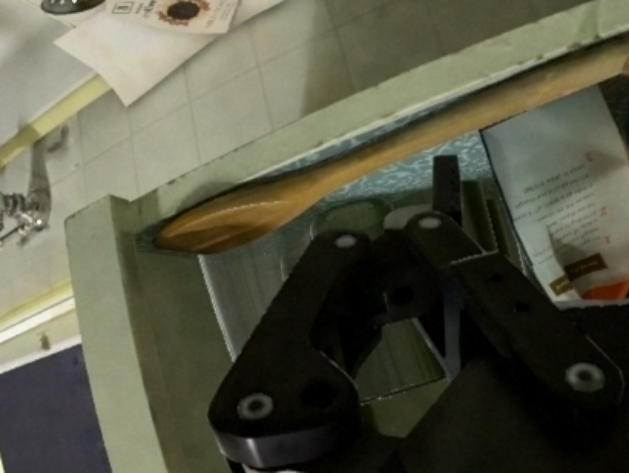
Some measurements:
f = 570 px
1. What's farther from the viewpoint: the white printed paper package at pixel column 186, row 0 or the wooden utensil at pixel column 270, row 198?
The white printed paper package.
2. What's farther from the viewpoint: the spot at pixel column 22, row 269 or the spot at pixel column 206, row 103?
The spot at pixel column 22, row 269.
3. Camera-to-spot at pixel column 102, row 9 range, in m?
0.635 metres.
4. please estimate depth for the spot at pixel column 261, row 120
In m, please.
0.674 metres.
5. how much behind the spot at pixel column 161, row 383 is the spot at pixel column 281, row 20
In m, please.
0.363 metres.
